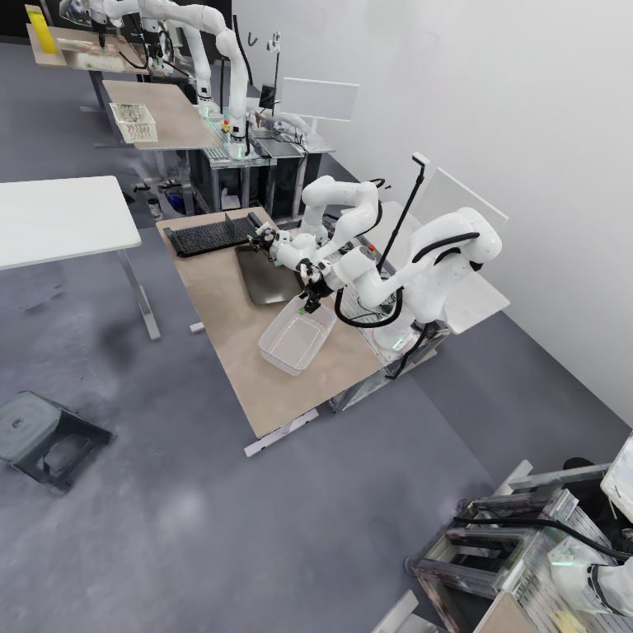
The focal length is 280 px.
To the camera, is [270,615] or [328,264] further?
[270,615]

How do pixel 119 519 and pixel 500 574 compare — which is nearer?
pixel 500 574

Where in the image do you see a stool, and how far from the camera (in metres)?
(37, 410), 1.232 metres

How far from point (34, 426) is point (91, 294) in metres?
1.20

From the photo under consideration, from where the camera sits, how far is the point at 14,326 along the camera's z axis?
1.84 meters

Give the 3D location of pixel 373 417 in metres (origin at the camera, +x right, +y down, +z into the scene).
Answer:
(0.411, 0.724, 2.002)

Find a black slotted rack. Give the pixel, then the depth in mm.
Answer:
(252, 219), 1558 mm

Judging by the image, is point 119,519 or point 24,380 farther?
point 24,380

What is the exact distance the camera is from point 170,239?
4.334 ft

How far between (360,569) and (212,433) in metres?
1.10

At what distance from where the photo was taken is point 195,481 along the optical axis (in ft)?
5.11

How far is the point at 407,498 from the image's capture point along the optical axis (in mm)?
1738

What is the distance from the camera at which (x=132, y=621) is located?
3.987 ft

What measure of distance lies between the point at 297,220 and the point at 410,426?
238.9 cm

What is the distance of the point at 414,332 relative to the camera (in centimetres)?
153.4

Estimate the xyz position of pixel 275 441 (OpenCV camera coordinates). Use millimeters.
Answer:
(-258, 790, 1768)

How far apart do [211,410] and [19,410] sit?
2.853 ft

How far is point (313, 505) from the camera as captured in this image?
63.33 inches

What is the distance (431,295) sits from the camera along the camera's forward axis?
1.11 m
